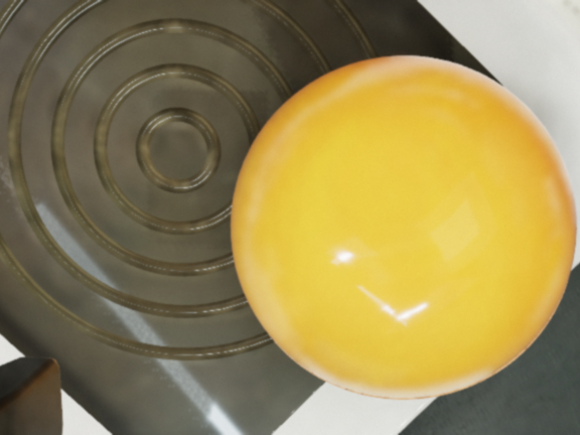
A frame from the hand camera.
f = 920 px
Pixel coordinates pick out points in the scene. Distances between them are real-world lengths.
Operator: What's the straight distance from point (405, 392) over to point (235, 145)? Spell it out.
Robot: Sixty-eight millimetres
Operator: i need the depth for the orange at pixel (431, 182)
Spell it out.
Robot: One hundred forty millimetres
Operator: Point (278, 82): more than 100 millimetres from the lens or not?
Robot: Yes
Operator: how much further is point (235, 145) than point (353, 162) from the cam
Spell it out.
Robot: Fifty-one millimetres
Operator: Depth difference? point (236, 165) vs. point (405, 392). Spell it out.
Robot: Forty-four millimetres
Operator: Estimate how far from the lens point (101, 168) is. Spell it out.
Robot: One hundred ninety-seven millimetres
